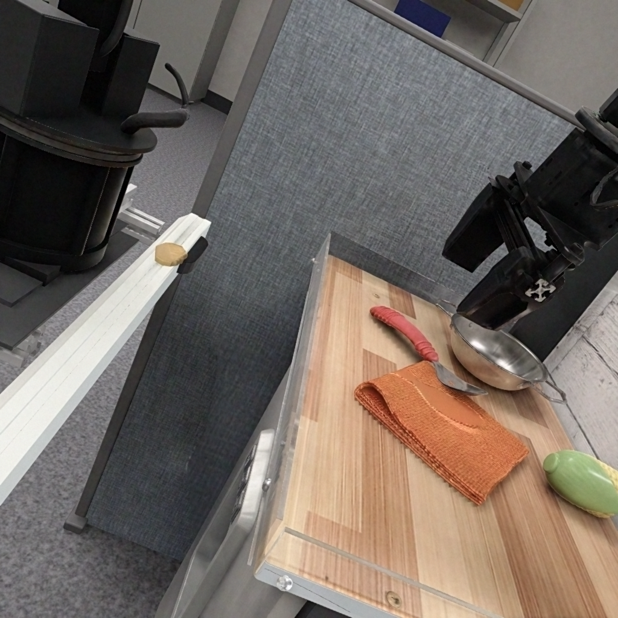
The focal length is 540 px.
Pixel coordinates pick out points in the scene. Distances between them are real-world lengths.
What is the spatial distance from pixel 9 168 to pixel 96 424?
0.857m

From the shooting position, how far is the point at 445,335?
0.543 m

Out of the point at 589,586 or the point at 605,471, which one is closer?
the point at 589,586

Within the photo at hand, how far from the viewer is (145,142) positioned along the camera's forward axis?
312mm

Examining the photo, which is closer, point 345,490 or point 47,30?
point 47,30

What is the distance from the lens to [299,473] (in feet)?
0.931

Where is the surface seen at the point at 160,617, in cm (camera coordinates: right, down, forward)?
(-18.8, 39.1, 68.3)

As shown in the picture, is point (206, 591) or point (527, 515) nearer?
point (527, 515)

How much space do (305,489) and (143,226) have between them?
304 mm

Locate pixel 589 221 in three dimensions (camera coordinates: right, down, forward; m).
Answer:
(0.142, -0.044, 0.273)

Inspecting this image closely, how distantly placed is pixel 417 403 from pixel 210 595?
0.225 metres

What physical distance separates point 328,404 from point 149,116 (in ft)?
0.664

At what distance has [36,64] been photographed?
0.807ft

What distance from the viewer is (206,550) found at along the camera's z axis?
549mm

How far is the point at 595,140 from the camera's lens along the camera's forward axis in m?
0.255

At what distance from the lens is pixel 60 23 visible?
24.6cm

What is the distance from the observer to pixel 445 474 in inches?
13.19
